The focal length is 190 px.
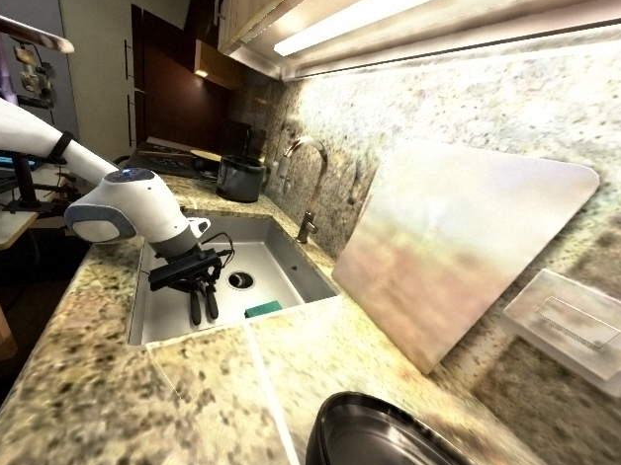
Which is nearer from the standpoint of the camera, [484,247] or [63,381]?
[63,381]

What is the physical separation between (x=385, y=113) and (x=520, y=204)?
0.383 m

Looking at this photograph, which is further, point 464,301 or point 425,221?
point 425,221

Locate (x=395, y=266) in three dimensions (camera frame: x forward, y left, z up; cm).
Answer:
(44.9, -19.4, -7.8)

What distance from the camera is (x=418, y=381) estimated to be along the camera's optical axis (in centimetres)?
36.2

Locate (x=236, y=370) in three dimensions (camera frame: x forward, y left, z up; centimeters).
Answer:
(28.6, 11.0, -20.5)

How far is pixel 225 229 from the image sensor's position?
813 mm

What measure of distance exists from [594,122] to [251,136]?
1138mm

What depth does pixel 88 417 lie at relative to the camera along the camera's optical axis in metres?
0.204

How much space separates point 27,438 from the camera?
181 mm

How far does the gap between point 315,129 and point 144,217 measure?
656 millimetres

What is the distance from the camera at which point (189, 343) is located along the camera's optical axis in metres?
0.299

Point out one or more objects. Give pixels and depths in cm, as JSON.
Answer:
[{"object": "black cooking pot", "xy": [238, 184], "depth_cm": 87.4}, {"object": "cutting board", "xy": [394, 268], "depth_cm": 45.0}]

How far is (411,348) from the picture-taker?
398mm

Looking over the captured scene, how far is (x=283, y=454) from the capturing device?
0.224m

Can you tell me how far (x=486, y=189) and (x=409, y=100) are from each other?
0.949 ft

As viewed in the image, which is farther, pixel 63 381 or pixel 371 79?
pixel 371 79

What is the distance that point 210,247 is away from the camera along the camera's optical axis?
2.561 feet
